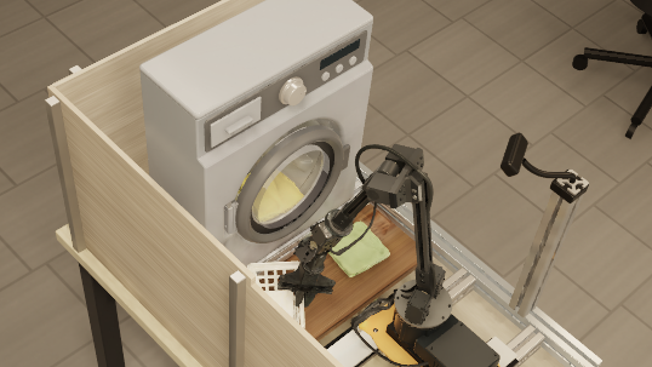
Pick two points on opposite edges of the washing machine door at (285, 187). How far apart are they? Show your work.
Physical size ~ 24.5 cm
Edge pixels: (242, 236), (336, 133)
Size in pixels = sqrt((336 - 242)**2 + (236 - 133)**2) = 139 px
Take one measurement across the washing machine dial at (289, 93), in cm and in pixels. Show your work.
Physical size ~ 4.8 cm
Edge pixels: (281, 102), (302, 81)
Size in pixels = sqrt((302 - 281)**2 + (102 - 81)**2) = 30 px
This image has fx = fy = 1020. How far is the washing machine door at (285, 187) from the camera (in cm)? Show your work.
Distance from the camera = focal length * physical size / size in pixels = 1020 * 24.5 / 139 = 179.8 cm
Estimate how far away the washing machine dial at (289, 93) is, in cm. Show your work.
Distance from the camera = focal length * physical size / size in pixels = 1020 * 4.8 / 30 = 163.2 cm
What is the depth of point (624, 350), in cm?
301.8
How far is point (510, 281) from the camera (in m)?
3.125
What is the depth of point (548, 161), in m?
3.455
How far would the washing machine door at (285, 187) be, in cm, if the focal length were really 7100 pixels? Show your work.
Distance from the camera = focal length * physical size / size in pixels = 7100 * 24.5 / 139 = 1251.4 cm
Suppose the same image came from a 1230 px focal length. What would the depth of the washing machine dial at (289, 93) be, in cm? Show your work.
Distance from the camera = focal length * physical size / size in pixels = 1230 * 4.8 / 30 = 196.8 cm
